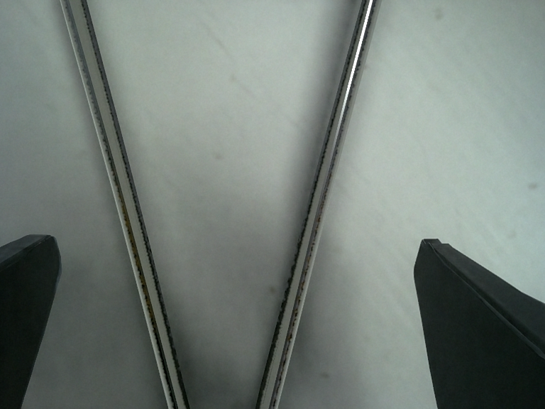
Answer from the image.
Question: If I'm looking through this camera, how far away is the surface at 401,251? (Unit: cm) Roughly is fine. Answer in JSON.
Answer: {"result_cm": 22}

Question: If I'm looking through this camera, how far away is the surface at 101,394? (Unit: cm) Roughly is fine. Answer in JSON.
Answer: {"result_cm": 22}

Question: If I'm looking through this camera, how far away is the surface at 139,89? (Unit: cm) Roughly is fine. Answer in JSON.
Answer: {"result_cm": 21}

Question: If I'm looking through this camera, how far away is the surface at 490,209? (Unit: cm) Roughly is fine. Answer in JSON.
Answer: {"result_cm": 22}

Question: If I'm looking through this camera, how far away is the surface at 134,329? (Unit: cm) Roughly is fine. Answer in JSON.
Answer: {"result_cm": 22}

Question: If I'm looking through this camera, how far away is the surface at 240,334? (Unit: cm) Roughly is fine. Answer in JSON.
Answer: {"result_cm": 22}

